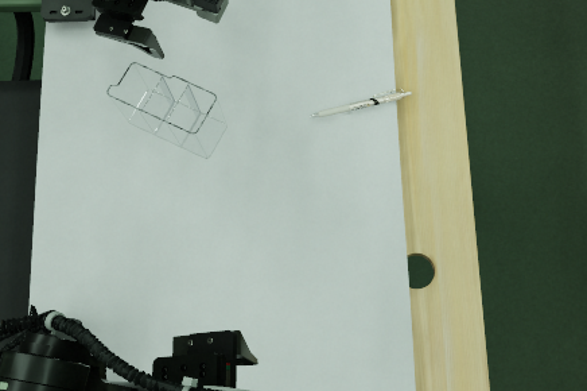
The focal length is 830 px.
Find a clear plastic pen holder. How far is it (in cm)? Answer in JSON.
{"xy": [197, 109], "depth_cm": 113.8}
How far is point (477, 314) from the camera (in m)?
1.12
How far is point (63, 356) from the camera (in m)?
0.53
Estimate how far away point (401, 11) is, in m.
1.25
